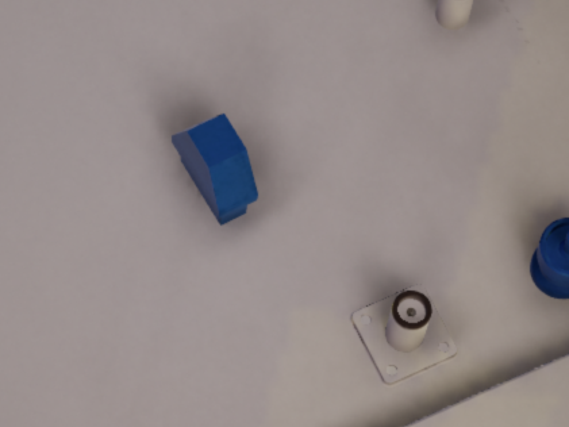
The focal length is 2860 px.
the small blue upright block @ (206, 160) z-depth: 0.60 m
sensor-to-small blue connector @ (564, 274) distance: 0.60 m
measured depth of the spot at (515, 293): 0.62 m
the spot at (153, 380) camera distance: 0.60 m
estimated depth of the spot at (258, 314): 0.61 m
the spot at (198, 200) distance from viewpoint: 0.62 m
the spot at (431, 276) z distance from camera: 0.62 m
